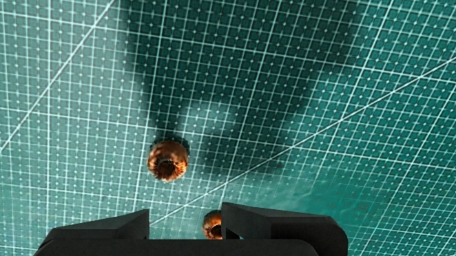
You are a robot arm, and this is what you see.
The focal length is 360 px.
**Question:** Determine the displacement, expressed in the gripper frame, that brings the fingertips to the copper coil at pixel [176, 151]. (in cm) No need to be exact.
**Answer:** left by 0 cm / up by 3 cm / forward by 2 cm

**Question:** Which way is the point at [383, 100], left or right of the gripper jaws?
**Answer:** right

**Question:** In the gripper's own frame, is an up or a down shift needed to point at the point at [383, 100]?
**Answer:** up

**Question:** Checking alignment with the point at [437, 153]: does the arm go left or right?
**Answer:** right

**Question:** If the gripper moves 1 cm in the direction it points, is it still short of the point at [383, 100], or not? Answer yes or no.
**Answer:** yes

